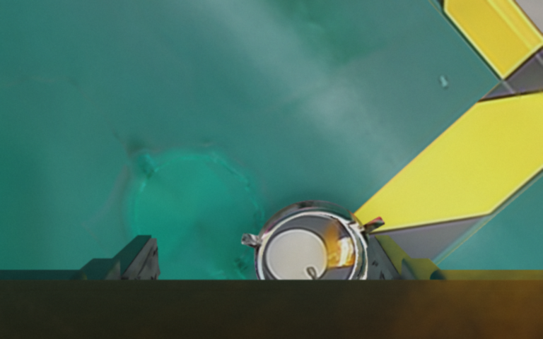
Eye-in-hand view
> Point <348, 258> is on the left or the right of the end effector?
right
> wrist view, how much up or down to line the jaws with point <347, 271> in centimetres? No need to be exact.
2 cm down
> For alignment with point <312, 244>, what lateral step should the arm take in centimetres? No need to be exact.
2 cm right
